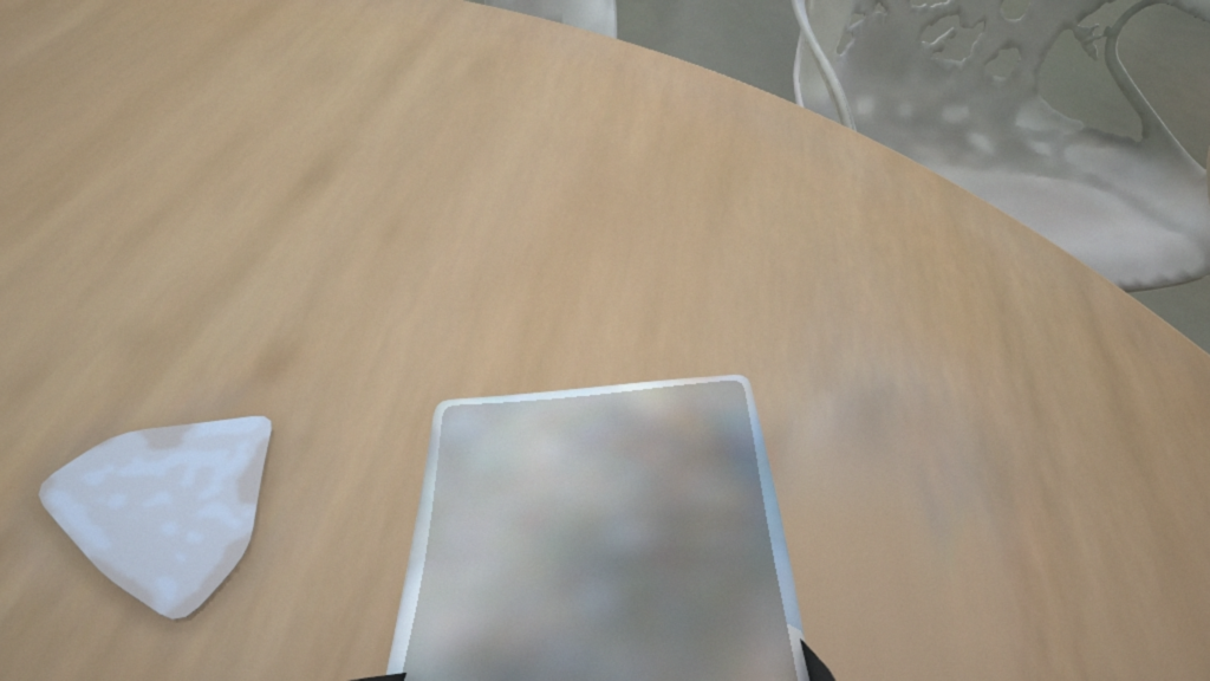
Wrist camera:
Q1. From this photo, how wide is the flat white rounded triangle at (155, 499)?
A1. 6.2 centimeters

